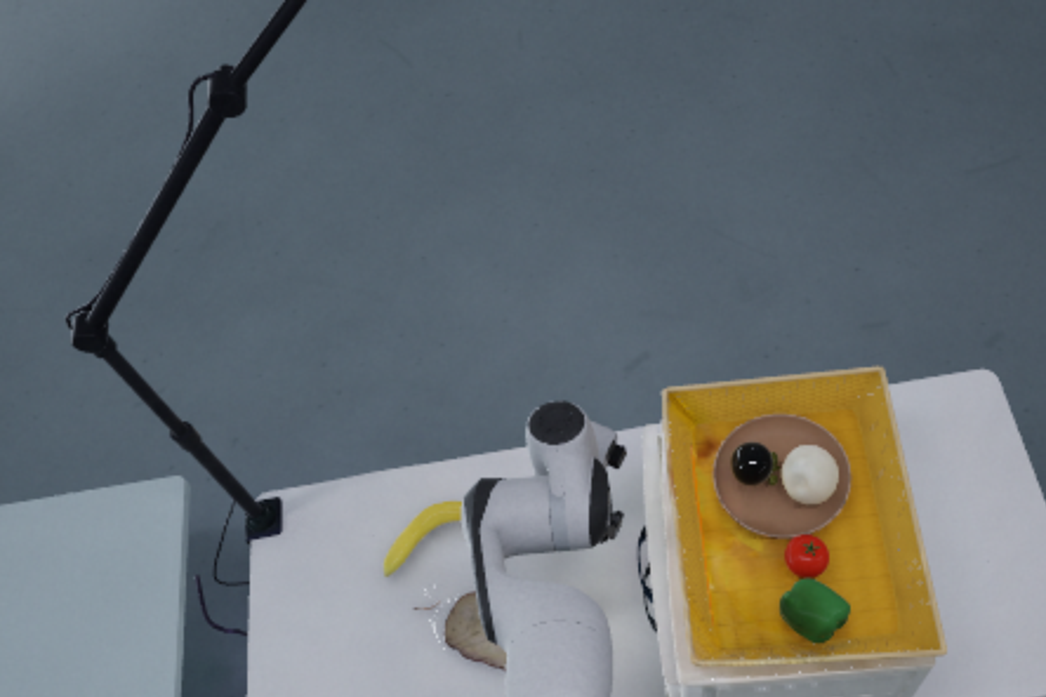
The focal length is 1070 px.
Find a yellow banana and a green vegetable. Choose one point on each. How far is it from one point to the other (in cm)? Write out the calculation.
Yellow banana: at (432, 512), depth: about 189.5 cm
Green vegetable: at (816, 611), depth: about 140.9 cm
Offset across the image: about 60.6 cm
Depth offset = 189.5 - 140.9 = 48.6 cm
Distance = sqrt(offset across the image^2 + depth offset^2) = sqrt(60.6^2 + 48.6^2) = 77.7 cm
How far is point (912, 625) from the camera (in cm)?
143.4
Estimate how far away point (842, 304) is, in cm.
299.1
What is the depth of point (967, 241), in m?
3.071
